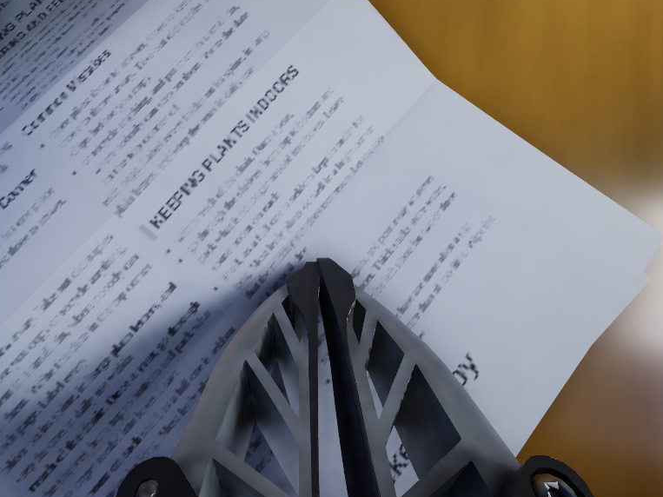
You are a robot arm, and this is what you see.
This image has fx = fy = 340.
Which sits further from the lens, the point at (302, 49) or the point at (418, 475)? Reply in plain English.
That would be the point at (302, 49).
Is the point at (646, 201) nearer to the camera than the point at (325, 444), or the other way round? Reply in plain English.
The closer one is the point at (325, 444).
Find the distance between the point at (418, 475) and the point at (325, 444). Round it. Reply in plain English.
Straight line: 3 cm.
How far is the point at (11, 382) from me, looking through this camera? Round it. Reply in plain English.
The depth is 8 cm.
The point at (208, 341) is how far from the point at (302, 49)? Round it. Reply in plain English.
Just about 10 cm.
depth from camera for the point at (41, 405)
Round it. Reply in plain English.
9 cm, roughly.
What's the camera depth reading for the point at (208, 341)? Round it. Reply in plain English.
Estimated at 10 cm.
